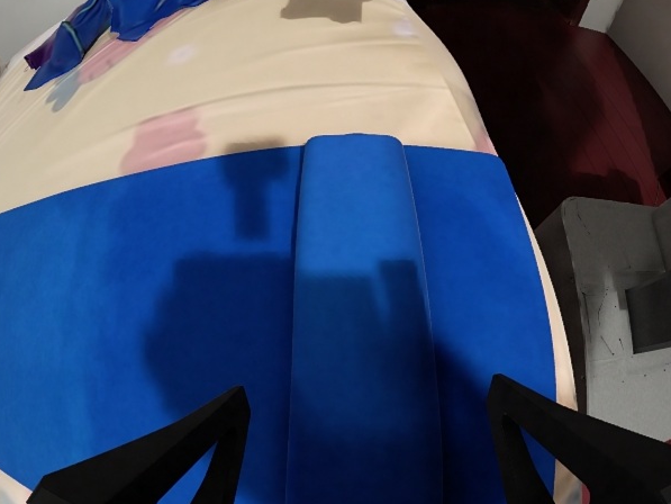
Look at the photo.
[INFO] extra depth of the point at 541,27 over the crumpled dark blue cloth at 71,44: 77.5 cm
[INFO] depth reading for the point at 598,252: 46.5 cm
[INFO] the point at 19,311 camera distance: 21.0 cm
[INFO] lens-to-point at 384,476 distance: 12.3 cm
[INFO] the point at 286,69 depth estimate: 28.7 cm
